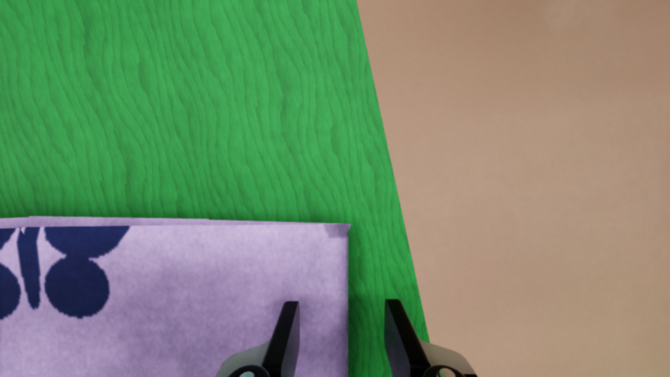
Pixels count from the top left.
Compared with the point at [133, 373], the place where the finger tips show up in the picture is higher.
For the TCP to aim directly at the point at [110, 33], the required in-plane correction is 4.1 inches left and 4.9 inches up.
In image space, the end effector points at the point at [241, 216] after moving up.
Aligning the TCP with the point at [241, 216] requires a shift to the left.
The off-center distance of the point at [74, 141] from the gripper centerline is 4.9 inches left.
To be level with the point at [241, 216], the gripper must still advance 0.7 inches.
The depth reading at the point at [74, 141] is 4.8 inches.
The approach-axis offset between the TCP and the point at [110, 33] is 0.7 inches.
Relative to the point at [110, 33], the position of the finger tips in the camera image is lower.
